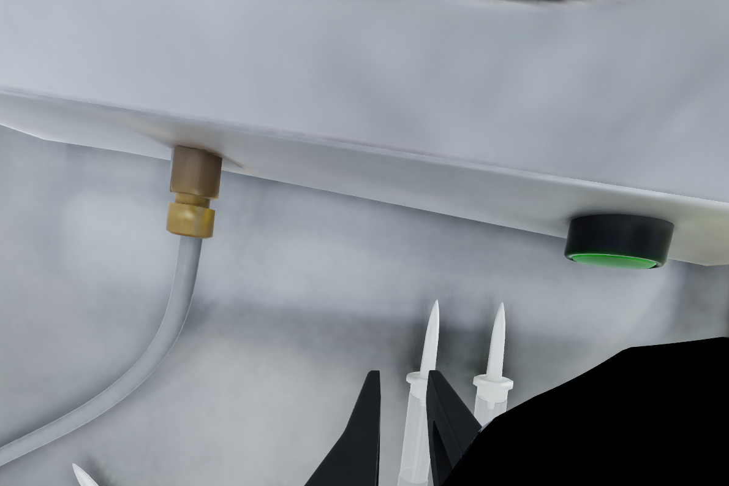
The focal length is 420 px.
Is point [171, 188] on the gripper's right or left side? Left
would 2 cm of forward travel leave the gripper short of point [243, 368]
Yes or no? Yes
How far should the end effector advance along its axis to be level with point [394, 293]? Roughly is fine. Approximately 5 cm
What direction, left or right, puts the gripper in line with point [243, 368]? Left
